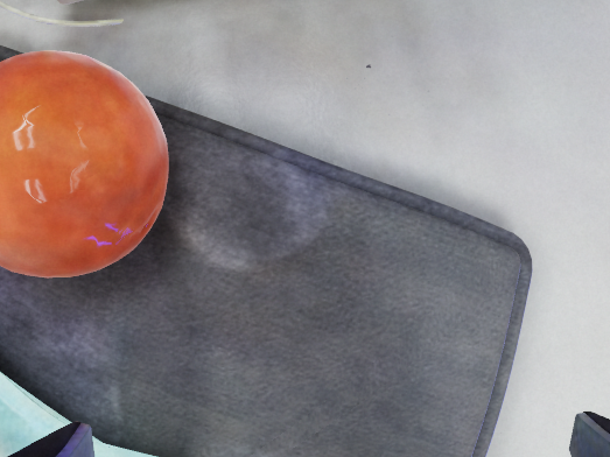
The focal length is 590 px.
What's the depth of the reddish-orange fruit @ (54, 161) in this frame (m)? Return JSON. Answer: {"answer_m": 0.149}
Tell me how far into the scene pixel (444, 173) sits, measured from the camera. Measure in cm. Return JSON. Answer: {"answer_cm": 24.4}
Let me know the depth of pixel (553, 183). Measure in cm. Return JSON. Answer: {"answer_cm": 24.3}
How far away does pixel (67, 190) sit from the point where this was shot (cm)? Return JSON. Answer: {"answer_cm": 15.2}
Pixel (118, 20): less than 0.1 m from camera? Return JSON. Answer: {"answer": false}
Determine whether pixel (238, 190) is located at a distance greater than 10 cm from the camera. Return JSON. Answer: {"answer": true}
